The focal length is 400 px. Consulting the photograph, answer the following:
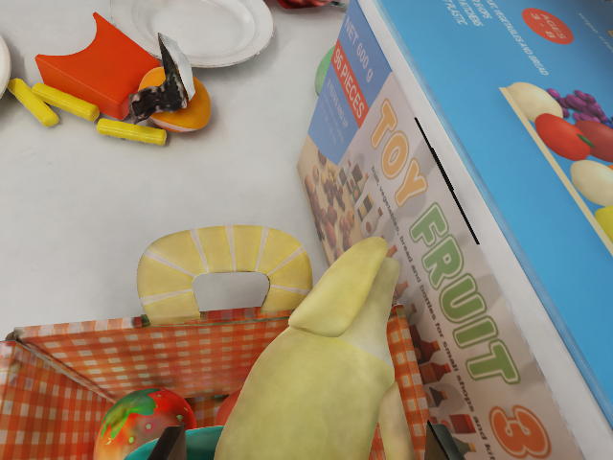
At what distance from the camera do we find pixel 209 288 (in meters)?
0.29

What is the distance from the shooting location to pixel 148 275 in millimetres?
176

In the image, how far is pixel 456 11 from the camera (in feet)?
0.69

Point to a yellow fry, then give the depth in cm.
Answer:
[57, 99], 32.2 cm

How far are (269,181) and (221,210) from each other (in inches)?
1.98

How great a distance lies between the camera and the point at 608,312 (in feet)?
0.44

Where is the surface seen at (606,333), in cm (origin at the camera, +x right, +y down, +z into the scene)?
(9.8, 3.4, 12.9)

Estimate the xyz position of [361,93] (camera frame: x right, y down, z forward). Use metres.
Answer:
(0.031, -0.077, 0.224)

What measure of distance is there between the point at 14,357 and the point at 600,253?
231 millimetres

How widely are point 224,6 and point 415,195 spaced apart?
355 mm

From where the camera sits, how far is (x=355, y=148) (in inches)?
9.47

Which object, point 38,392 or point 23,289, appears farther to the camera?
point 23,289

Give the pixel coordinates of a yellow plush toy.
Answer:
[292, 392]

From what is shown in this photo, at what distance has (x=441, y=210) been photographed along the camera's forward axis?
0.17 meters

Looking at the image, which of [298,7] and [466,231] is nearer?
[466,231]

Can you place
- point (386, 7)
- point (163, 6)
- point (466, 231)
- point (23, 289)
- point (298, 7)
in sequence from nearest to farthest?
1. point (466, 231)
2. point (386, 7)
3. point (23, 289)
4. point (163, 6)
5. point (298, 7)

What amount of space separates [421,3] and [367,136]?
0.07 meters

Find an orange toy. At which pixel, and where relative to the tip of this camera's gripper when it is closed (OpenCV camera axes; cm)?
[172,87], offset (-10.3, -18.7, 15.1)

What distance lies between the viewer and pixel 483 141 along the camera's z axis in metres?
0.16

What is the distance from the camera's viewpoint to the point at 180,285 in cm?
17.9
